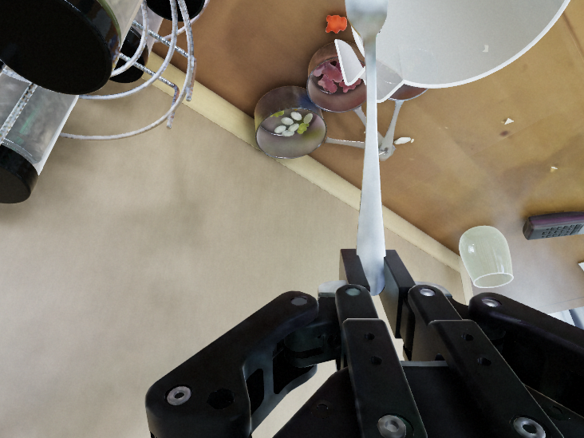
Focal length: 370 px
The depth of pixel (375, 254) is 15.8 cm.
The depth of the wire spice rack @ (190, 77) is 22.1 cm.
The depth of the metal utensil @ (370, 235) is 15.9 cm.
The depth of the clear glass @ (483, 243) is 63.2 cm.
